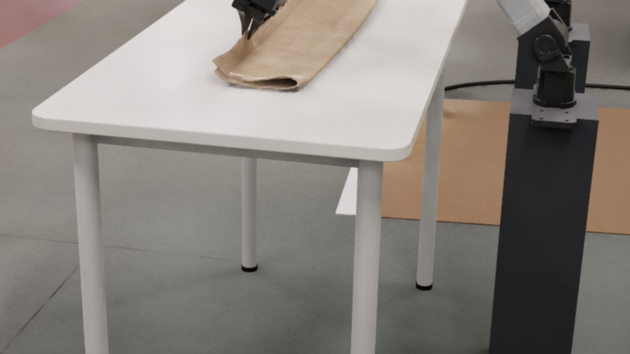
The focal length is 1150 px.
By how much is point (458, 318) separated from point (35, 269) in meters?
1.128

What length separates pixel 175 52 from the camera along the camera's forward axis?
2132 millimetres

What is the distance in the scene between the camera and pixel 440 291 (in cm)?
297.7

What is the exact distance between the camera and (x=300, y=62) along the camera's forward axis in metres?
2.052

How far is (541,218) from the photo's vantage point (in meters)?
1.904

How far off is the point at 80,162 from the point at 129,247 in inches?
53.69

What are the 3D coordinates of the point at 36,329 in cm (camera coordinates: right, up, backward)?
(-67.1, -36.6, -276.9)

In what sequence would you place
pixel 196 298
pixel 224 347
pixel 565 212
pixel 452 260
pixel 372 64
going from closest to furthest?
pixel 565 212 < pixel 372 64 < pixel 224 347 < pixel 196 298 < pixel 452 260

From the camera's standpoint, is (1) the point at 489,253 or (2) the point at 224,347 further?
(1) the point at 489,253

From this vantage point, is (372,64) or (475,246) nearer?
(372,64)

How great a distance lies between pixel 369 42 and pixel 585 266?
1202mm

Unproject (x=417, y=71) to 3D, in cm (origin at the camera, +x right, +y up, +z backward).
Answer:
(18.4, 18.8, -205.1)

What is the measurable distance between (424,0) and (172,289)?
1001 mm

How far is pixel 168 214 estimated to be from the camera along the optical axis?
3.422 meters

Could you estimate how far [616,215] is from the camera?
344.4cm

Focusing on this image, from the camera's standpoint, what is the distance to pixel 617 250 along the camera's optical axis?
3222mm

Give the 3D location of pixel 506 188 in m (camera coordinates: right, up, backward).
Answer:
(0.316, -0.020, -1.897)

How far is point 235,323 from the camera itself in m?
2.807

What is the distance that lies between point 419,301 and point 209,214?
0.793m

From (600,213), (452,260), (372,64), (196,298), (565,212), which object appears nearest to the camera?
(565,212)

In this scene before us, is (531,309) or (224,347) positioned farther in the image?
(224,347)

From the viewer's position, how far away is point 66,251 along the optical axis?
3176 mm

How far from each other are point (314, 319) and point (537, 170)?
1081 millimetres
